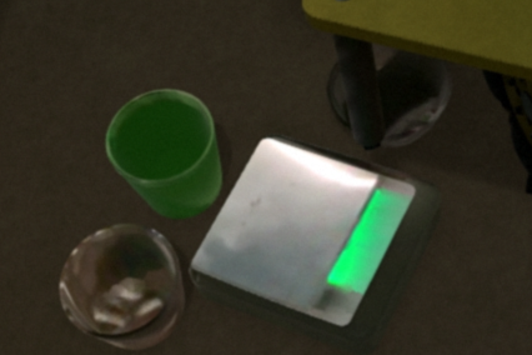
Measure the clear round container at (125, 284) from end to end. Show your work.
Actual size: about 9.1 cm
Edge pixels: (122, 223), (122, 347)
Size in pixels = 347 - 223 = 124 px
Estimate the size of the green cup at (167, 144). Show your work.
Actual size: about 10.0 cm
Edge pixels: (127, 102), (216, 197)
Size in pixels = sqrt((216 - 127)^2 + (197 - 102)^2) = 130 px
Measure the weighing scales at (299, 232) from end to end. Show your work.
Actual size: about 14.4 cm
Edge pixels: (225, 204), (411, 275)
Size in pixels = sqrt((411 - 225)^2 + (275 - 204)^2) = 199 px
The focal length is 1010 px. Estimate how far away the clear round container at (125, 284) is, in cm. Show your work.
Depth = focal length * actual size / size in pixels = 1010 * 9.1 / 124 = 74.1 cm
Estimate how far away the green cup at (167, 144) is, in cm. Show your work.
Depth = focal length * actual size / size in pixels = 1010 * 10.0 / 130 = 77.7 cm
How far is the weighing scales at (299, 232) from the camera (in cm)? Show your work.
Depth = focal length * actual size / size in pixels = 1010 * 14.4 / 199 = 73.1 cm
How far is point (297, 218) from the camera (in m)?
0.721
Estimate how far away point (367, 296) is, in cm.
70.3
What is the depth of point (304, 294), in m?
0.695
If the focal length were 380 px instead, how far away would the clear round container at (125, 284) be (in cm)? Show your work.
Depth = focal length * actual size / size in pixels = 380 * 9.1 / 124 = 27.9 cm
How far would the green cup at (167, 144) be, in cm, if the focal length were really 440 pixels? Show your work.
Depth = focal length * actual size / size in pixels = 440 * 10.0 / 130 = 33.8 cm
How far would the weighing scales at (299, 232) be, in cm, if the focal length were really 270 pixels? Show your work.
Depth = focal length * actual size / size in pixels = 270 * 14.4 / 199 = 19.5 cm
